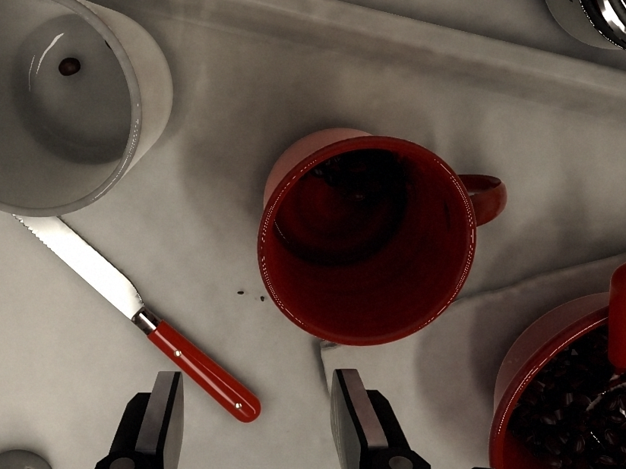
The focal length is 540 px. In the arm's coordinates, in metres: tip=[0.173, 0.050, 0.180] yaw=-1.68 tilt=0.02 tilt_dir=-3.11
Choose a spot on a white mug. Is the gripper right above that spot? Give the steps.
White mug: at (2, 74)
Going straight down, the gripper lands at: (248, 231)
Gap right in the image ≈ -0.116 m
Gap up in the image ≈ 0.086 m
Image right, in the arm's axes = (cos(yaw), sin(yaw)) = (cos(-1.68), sin(-1.68)) = (-0.109, -0.994)
Image up, in the arm's axes = (-sin(yaw), cos(yaw)) = (0.994, -0.109)
Move = gap right × image right + gap up × image up = -0.116 × (-0.109, -0.994) + 0.086 × (0.994, -0.109) = (0.098, 0.106) m
Goal = tip + move = (0.173, 0.050) + (0.098, 0.106) = (0.271, 0.156) m
Length of the move = √(0.098² + 0.106²) = 0.144 m
Lined up (within 0.02 m)? 0.144 ≥ 0.02, so no
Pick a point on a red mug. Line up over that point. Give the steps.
Red mug: at (316, 253)
Going straight down, the gripper lands at: (248, 231)
Gap right in the image ≈ 0.039 m
Gap up in the image ≈ -0.013 m
Image right, in the arm's axes = (cos(yaw), sin(yaw)) = (cos(-1.68), sin(-1.68)) = (-0.109, -0.994)
Image up, in the arm's axes = (-sin(yaw), cos(yaw)) = (0.994, -0.109)
Move = gap right × image right + gap up × image up = 0.039 × (-0.109, -0.994) + (-0.013) × (0.994, -0.109) = (-0.017, -0.037) m
Goal = tip + move = (0.173, 0.050) + (-0.017, -0.037) = (0.156, 0.013) m
Length of the move = √((-0.017)² + (-0.037)²) = 0.041 m
Lined up already (within 0.02 m)? 0.041 ≥ 0.02, so no
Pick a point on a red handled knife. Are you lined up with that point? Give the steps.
Red handled knife: at (46, 227)
Going straight down, the gripper lands at: (248, 231)
Gap right in the image ≈ -0.113 m
Gap up in the image ≈ 0.004 m
Image right, in the arm's axes = (cos(yaw), sin(yaw)) = (cos(-1.68), sin(-1.68)) = (-0.109, -0.994)
Image up, in the arm's axes = (-sin(yaw), cos(yaw)) = (0.994, -0.109)
Move = gap right × image right + gap up × image up = -0.113 × (-0.109, -0.994) + 0.004 × (0.994, -0.109) = (0.016, 0.112) m
Goal = tip + move = (0.173, 0.050) + (0.016, 0.112) = (0.189, 0.162) m
Length of the move = √(0.016² + 0.112²) = 0.113 m
Lined up (within 0.02 m)? 0.113 ≥ 0.02, so no
